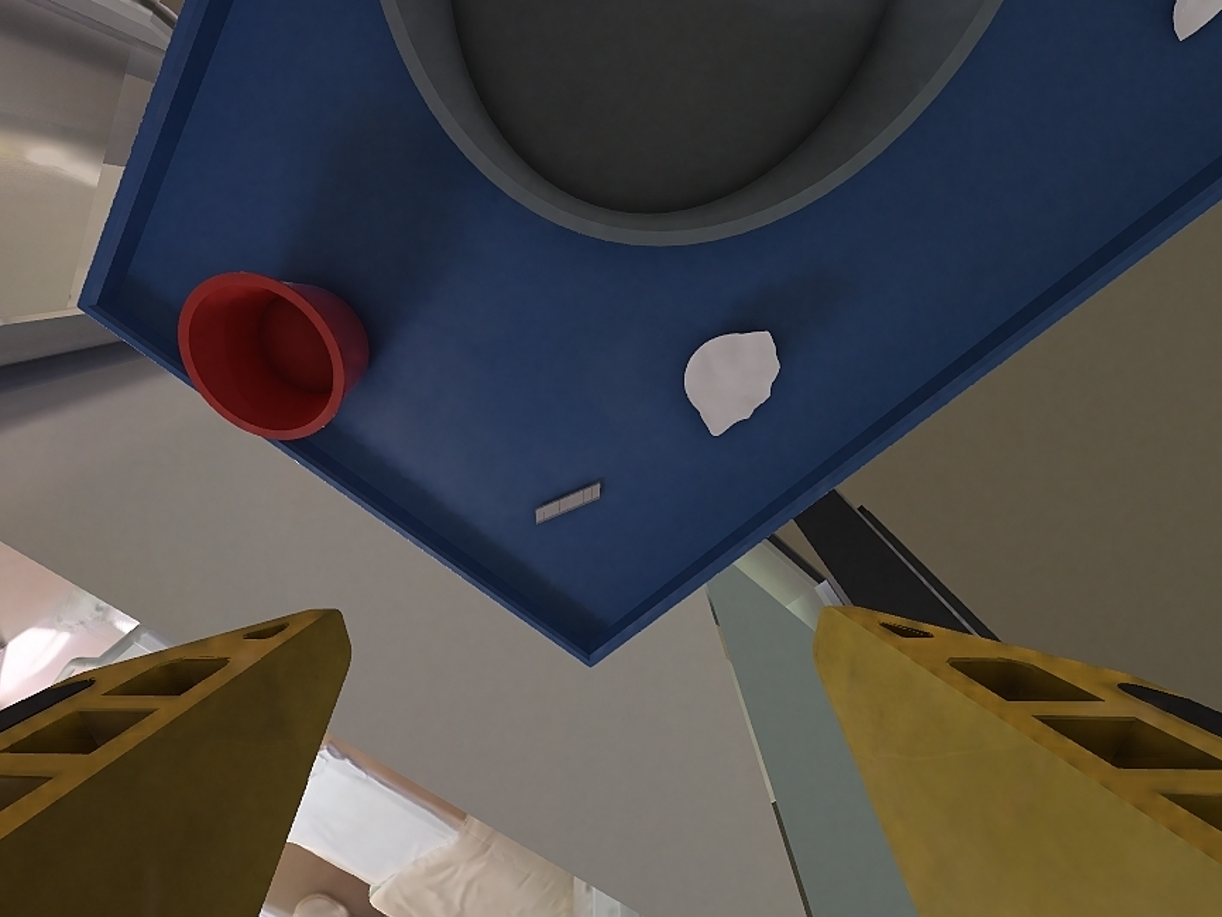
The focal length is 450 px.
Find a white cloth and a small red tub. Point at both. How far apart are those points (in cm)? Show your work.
White cloth: at (733, 391), depth ≈ 20.0 cm
Small red tub: at (250, 373), depth ≈ 22.0 cm
Gap across the image ≈ 22.6 cm
Depth gap = 22.0 − 20.0 = 2.0 cm
Straight-line distance = √(gap across the image² + depth gap²) = √(22.6² + 2.0²) = 22.7 cm
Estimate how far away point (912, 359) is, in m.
0.207
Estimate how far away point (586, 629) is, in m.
0.288
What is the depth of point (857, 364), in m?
0.210
